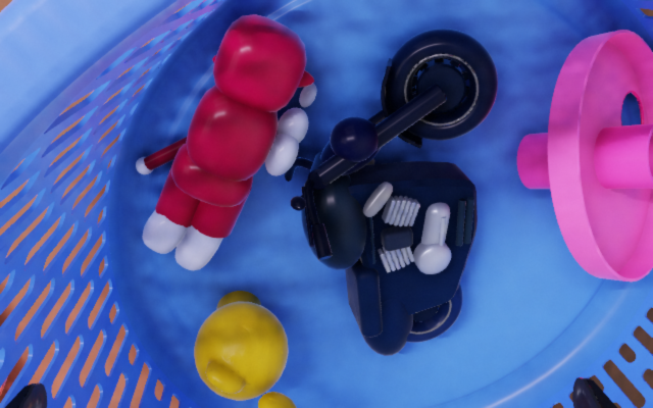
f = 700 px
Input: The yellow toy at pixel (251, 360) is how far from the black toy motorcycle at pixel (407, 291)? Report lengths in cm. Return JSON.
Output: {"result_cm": 10.7}
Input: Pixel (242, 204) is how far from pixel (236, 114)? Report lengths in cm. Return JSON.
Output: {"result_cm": 6.2}
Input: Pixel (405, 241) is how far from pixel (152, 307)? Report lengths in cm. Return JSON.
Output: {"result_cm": 17.3}
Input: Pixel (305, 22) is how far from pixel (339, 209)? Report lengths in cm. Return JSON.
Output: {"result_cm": 10.5}
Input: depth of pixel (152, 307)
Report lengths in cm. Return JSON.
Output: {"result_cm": 45.8}
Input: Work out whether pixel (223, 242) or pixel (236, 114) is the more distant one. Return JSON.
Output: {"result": "pixel (223, 242)"}
